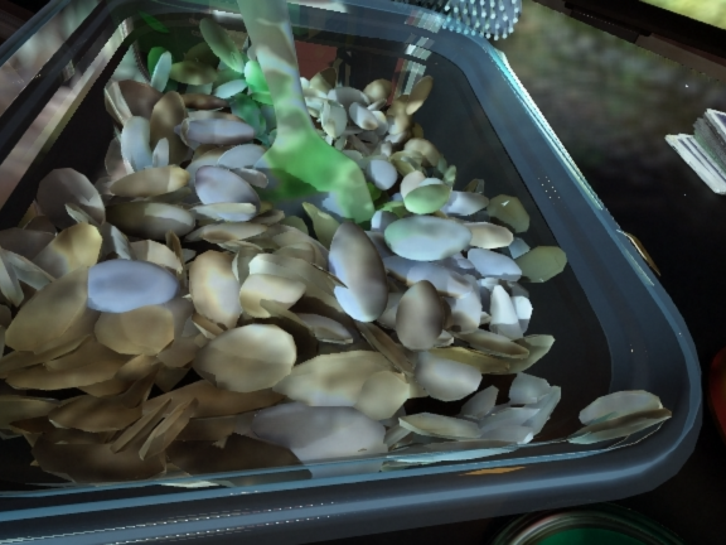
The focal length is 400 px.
Q: From the camera's point of view, is the seed at x=414, y=244 or the point at x=431, y=170 farther away? Reply in plain English.
A: Checking the point at x=431, y=170 against the seed at x=414, y=244, the farther from the camera turns out to be the point at x=431, y=170.
Q: The seed at x=414, y=244 and the point at x=337, y=245: distance? Reply in plain English.
A: The Euclidean distance from the seed at x=414, y=244 to the point at x=337, y=245 measures 2.0cm.
Q: Please report the distance between the lens and the point at x=308, y=324. Reply in plain English.
A: From the lens, the point at x=308, y=324 is about 7.9cm away.
Q: Taking depth into account, what's the distance between the point at x=368, y=305 and the point at x=431, y=170? Reply in plain English.
A: The actual distance between the point at x=368, y=305 and the point at x=431, y=170 is close to 9.9cm.
Q: Tell me the distance from the viewpoint to the point at x=473, y=198. Reply in plain English.
A: The point at x=473, y=198 has a depth from the camera of 12.2cm.
Q: Does the point at x=264, y=314 lie beyond 6cm of the camera? Answer yes or no.
A: yes
Q: Can you tell how far the point at x=337, y=245 is from the camera? Reply in plain English.
A: The range from the camera to the point at x=337, y=245 is 9.1cm.
